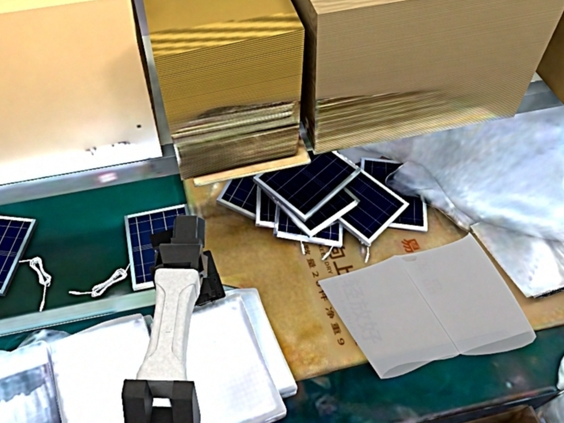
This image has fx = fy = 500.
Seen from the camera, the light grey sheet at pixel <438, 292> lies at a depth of 116.8 cm.
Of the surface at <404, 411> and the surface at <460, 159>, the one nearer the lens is the surface at <404, 411>.
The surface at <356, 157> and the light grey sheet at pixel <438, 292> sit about 43.8 cm from each other.
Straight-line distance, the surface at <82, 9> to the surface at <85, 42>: 4.7 cm.
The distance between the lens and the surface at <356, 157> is 140.7 cm.
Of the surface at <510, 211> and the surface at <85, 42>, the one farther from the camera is the surface at <510, 211>.
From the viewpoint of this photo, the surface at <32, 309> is 112.0 cm away.
